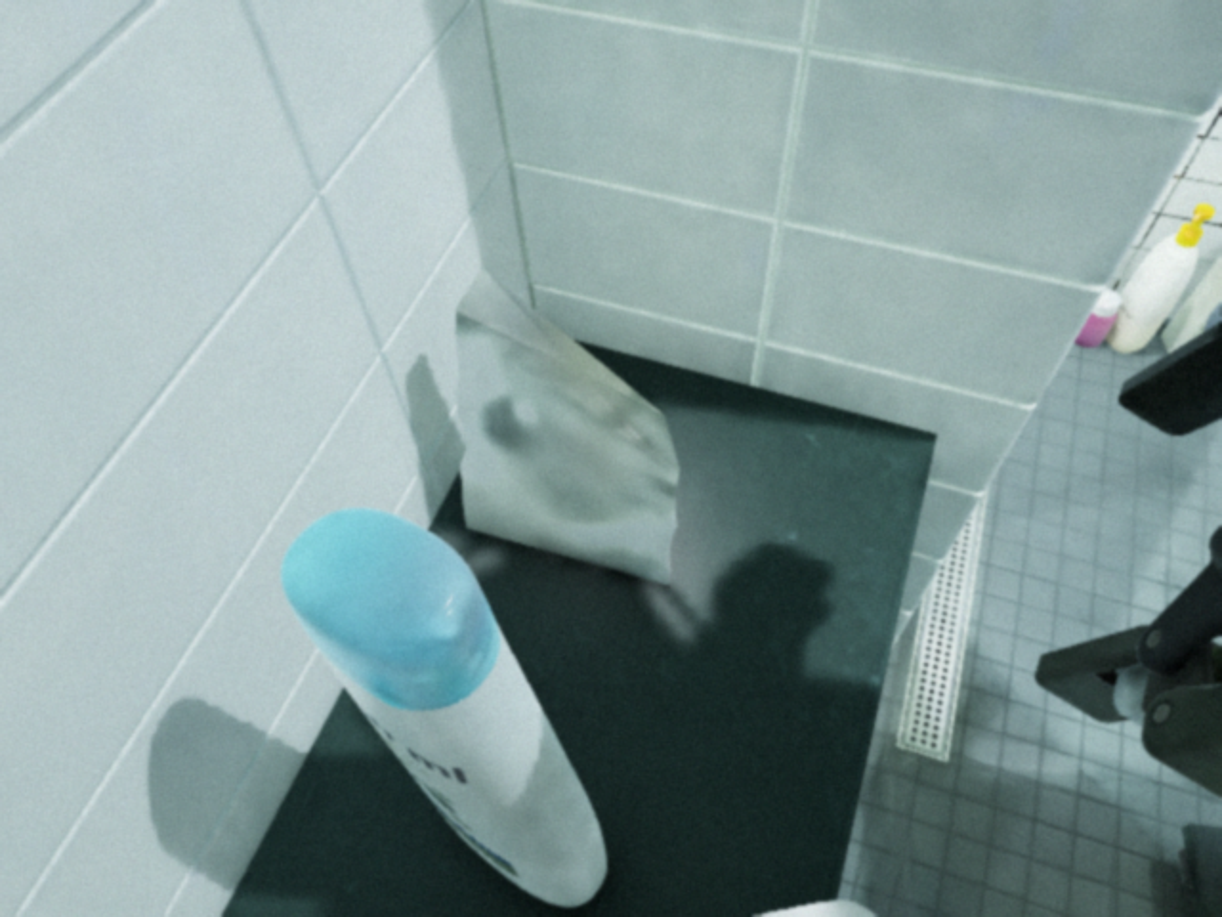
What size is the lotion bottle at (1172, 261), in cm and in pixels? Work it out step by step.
Actual size ≈ 29.2 cm
Edges: (1114, 349), (1210, 205)
Size in the image = √((1210 − 1114)² + (349 − 205)²) = 173 px
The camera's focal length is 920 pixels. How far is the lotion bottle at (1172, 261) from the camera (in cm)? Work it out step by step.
Depth = focal length × actual size / size in the image = 920 × 29.2 / 173 = 155.3 cm
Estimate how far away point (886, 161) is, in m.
0.326
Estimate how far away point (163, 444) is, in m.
0.238
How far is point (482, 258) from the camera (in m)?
0.393
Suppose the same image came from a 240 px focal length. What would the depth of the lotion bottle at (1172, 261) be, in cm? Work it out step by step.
Depth = focal length × actual size / size in the image = 240 × 29.2 / 173 = 40.5 cm
